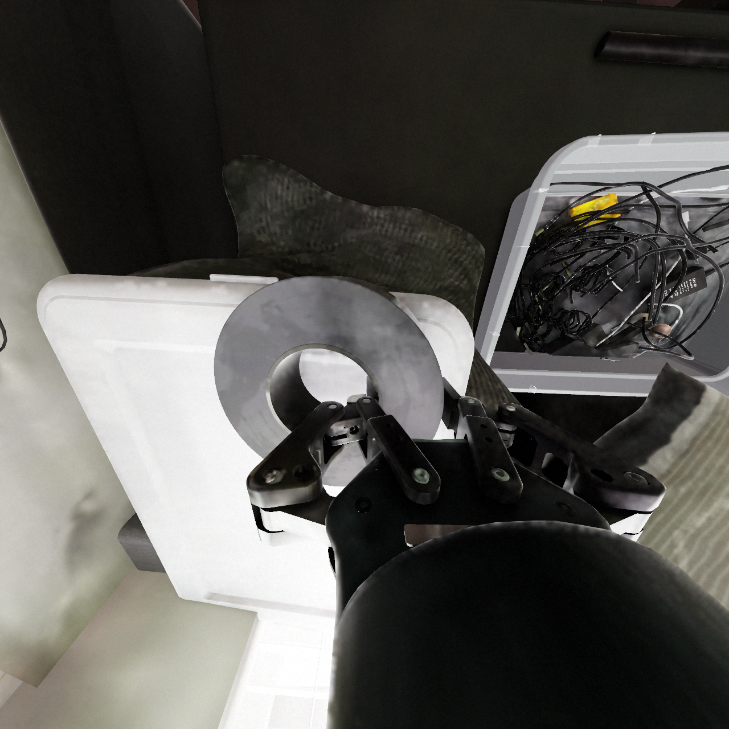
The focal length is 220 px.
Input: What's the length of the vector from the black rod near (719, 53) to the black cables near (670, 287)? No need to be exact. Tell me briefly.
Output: From the black rod near (719, 53) to the black cables near (670, 287) it is 35 centimetres.
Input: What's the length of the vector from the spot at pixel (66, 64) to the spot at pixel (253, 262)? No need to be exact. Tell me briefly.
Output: From the spot at pixel (66, 64) to the spot at pixel (253, 262) it is 27 centimetres.
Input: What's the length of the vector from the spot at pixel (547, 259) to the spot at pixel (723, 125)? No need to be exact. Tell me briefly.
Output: From the spot at pixel (547, 259) to the spot at pixel (723, 125) it is 31 centimetres.
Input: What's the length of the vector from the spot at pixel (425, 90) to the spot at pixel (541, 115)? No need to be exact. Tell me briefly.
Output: From the spot at pixel (425, 90) to the spot at pixel (541, 115) it is 21 centimetres.
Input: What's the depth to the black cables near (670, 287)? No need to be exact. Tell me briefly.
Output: Relative to the camera, the black cables near (670, 287) sits at a depth of 46 centimetres.
